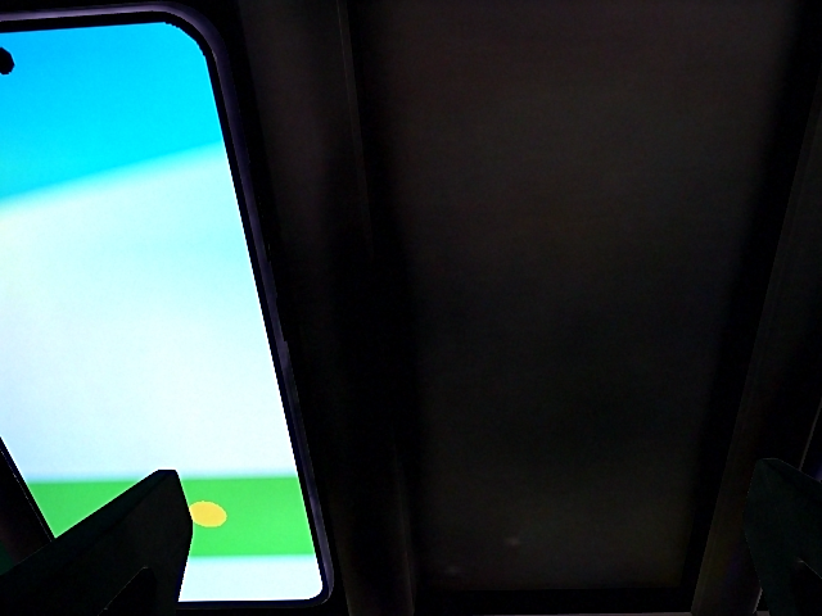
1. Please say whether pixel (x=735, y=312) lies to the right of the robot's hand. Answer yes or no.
Yes
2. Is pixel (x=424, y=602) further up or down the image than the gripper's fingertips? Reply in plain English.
In the image, pixel (x=424, y=602) appears further down.
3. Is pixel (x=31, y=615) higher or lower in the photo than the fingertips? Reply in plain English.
Pixel (x=31, y=615) is lower in the photo.
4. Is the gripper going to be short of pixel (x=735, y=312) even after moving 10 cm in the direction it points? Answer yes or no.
No
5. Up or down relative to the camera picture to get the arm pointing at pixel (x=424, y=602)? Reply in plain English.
Down, in its own frame.
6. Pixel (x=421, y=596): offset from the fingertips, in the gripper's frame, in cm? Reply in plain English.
Move the gripper 0.6 cm left, 9.8 cm down and 5.3 cm forward.
